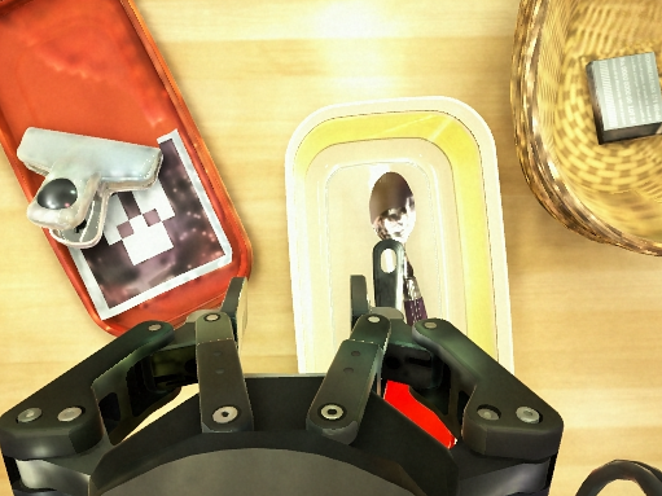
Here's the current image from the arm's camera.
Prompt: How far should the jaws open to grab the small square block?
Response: About 0.041 m.

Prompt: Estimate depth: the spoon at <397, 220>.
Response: About 0.321 m.

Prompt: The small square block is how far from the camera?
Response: About 0.295 m.

